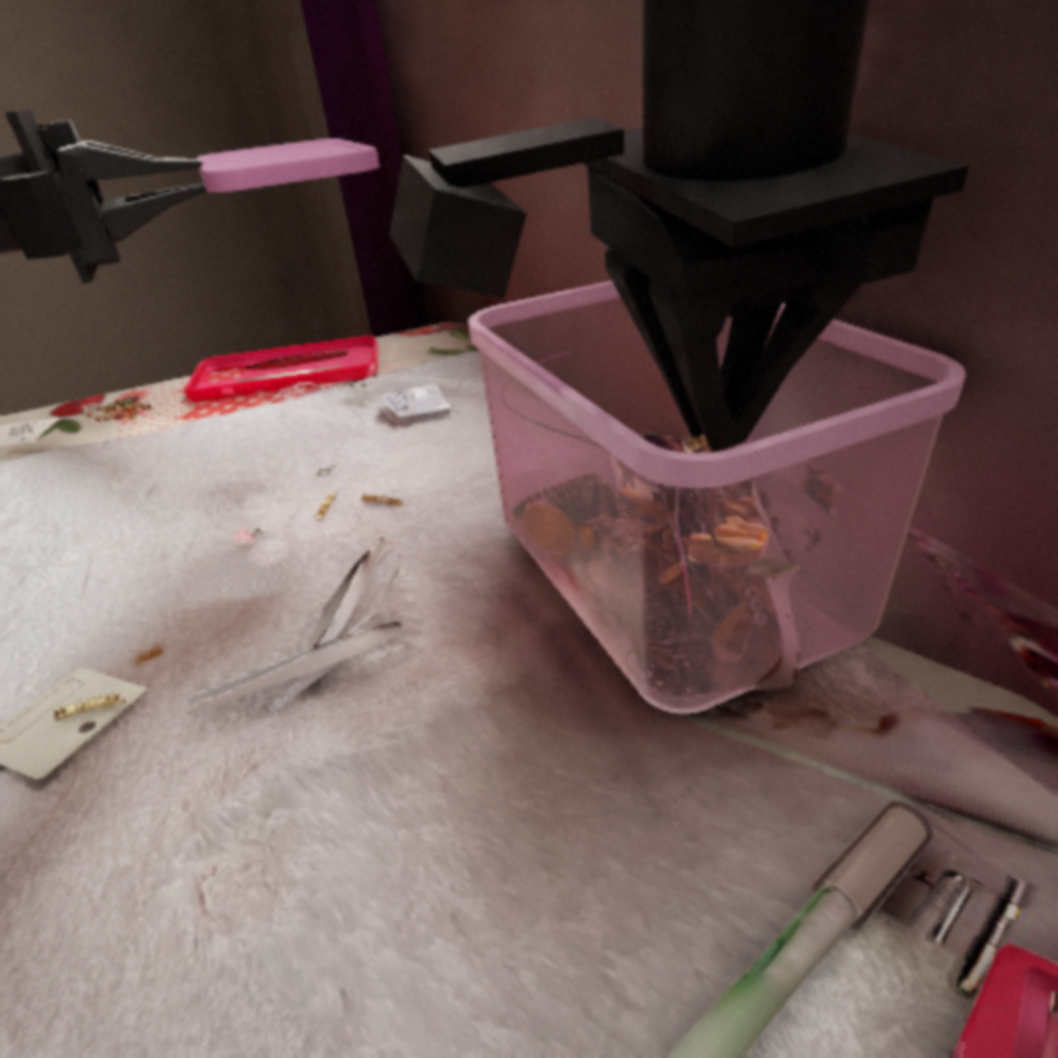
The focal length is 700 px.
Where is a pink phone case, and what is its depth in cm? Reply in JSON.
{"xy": [364, 350], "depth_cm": 61.2}
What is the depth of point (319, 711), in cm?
26.2
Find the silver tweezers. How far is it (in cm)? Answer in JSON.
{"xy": [290, 664], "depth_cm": 26.6}
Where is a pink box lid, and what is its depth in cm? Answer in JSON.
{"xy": [327, 160], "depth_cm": 46.9}
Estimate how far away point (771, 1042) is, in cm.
16.6
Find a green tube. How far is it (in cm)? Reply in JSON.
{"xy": [811, 930], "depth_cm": 17.5}
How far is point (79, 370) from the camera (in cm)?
167.8
